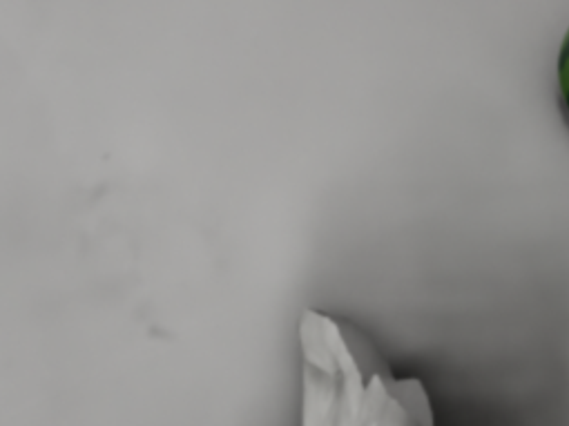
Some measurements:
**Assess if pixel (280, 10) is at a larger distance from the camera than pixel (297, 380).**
yes

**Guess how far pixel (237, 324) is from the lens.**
From where the picture was taken, pixel (237, 324) is about 11.9 centimetres away.

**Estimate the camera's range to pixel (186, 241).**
Pixel (186, 241) is at a depth of 12.7 centimetres.

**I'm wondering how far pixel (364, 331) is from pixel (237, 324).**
The direct distance between pixel (237, 324) and pixel (364, 331) works out to 3.5 centimetres.

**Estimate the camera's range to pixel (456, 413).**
The distance between the lens and pixel (456, 413) is 10.4 centimetres.

